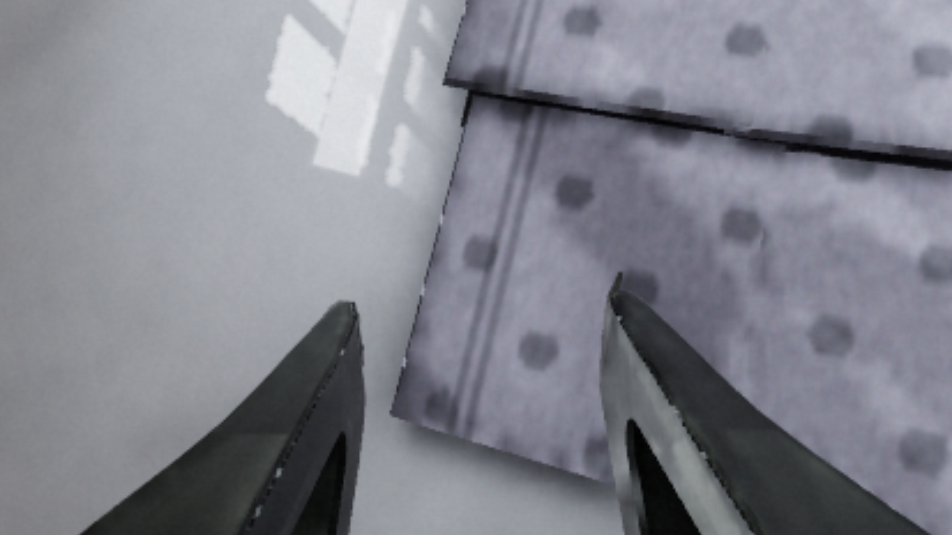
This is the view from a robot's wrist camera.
* **the surface at (704,296) depth from viewpoint:** 134 mm
* **the surface at (455,337) forward separation from the gripper tips along the tool axis:** 29 mm
* **left or right from the gripper to the surface at (704,296):** right
